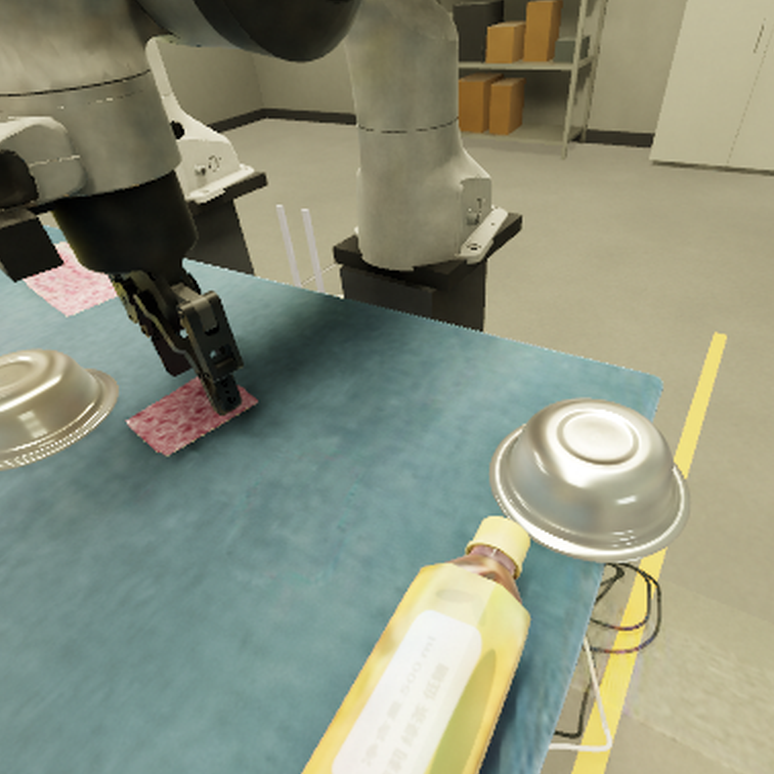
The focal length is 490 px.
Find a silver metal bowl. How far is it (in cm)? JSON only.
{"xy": [603, 463], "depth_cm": 30.4}
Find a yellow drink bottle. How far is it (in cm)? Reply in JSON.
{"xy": [441, 691], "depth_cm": 19.7}
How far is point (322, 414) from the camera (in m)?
0.419
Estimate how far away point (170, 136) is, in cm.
28.7
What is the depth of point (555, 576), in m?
0.297
